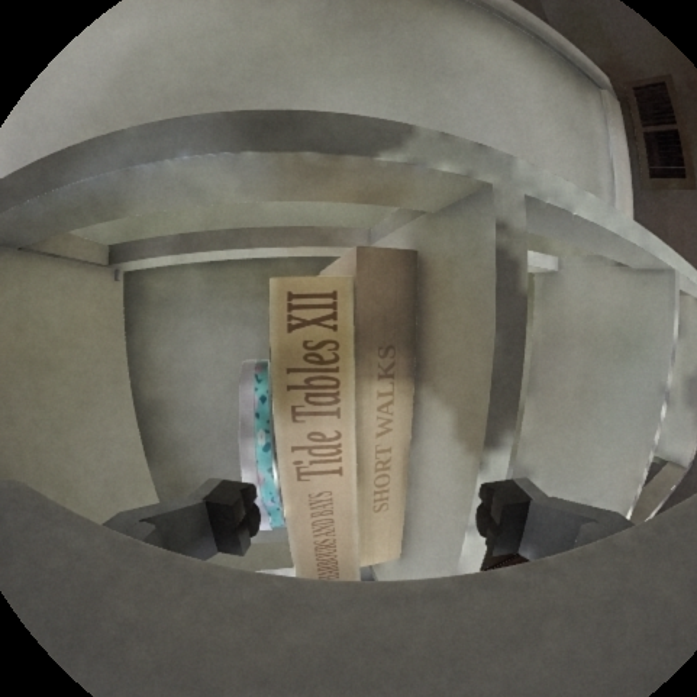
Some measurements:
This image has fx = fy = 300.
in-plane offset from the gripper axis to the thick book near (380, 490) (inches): right 0.3, then down 1.4
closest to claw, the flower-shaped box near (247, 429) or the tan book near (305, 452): tan book
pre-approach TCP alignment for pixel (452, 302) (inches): right 1.4, then up 2.6
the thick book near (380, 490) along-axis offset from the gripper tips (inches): 3.1
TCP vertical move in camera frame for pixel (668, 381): up
